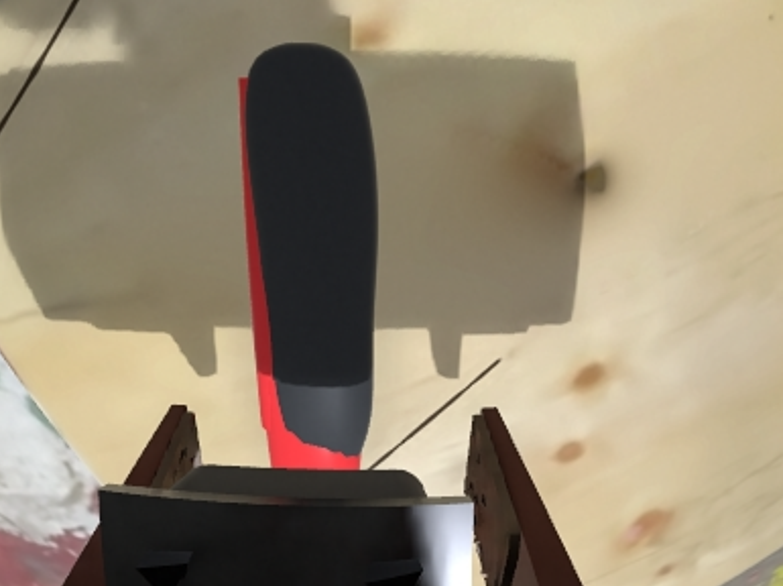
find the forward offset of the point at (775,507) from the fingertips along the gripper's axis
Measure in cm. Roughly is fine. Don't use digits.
four centimetres
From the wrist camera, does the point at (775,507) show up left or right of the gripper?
right
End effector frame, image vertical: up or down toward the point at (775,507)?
down
